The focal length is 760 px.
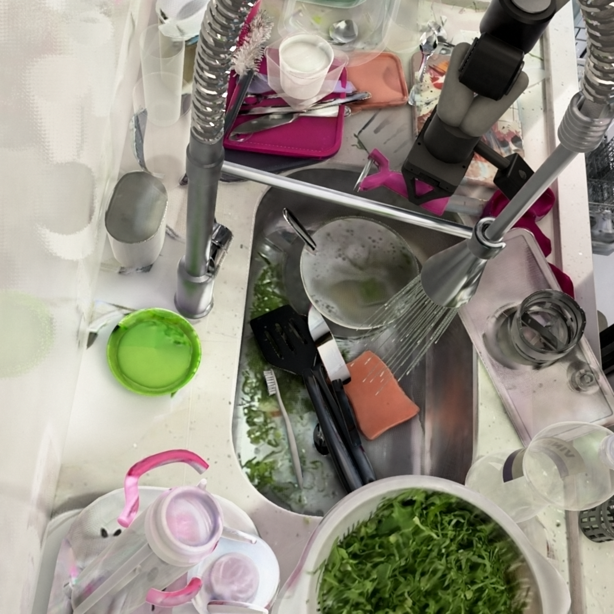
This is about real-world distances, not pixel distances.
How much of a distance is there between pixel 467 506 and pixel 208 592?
262 millimetres

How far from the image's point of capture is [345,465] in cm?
102.0

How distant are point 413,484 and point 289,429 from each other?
0.331 meters

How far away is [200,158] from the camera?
1.975 ft

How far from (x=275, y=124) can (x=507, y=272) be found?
14.08 inches

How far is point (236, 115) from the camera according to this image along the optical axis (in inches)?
38.84

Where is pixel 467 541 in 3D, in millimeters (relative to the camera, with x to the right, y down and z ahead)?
(156, 227, 736)

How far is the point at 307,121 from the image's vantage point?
1.015m

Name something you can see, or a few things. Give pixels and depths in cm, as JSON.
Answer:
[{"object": "pink peeler", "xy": [392, 181], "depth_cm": 95.5}, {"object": "chrome tap", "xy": [456, 274], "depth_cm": 69.4}, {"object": "white colander", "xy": [534, 585], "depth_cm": 71.4}, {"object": "translucent oval container", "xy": [133, 201], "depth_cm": 86.0}, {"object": "pink-handled cup", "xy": [130, 577], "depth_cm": 61.8}]

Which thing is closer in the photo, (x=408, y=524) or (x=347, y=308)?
(x=408, y=524)

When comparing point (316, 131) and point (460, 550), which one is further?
point (316, 131)

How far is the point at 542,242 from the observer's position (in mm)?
990

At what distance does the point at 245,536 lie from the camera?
61.5 centimetres

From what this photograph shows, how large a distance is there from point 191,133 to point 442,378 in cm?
60.0

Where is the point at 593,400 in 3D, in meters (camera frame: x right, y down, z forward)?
(0.344, 0.113, 0.912)

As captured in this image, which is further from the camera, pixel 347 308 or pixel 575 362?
pixel 347 308

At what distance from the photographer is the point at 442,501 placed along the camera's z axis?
0.743m

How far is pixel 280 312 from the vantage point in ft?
3.623
